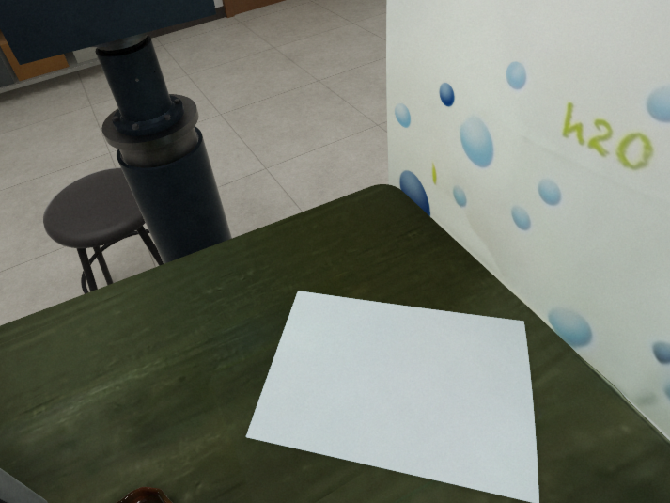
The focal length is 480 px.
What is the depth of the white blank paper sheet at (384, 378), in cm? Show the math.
Physical size ~ 29.7 cm
Edges: (275, 354), (533, 413)
Size in the image = sqrt((533 - 275)**2 + (413 - 354)**2) = 265 px
Distance = focal length * physical size / size in the image = 480 * 29.7 / 265 = 53.8 cm
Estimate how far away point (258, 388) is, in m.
0.573
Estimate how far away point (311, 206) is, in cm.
195.2
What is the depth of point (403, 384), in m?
0.556
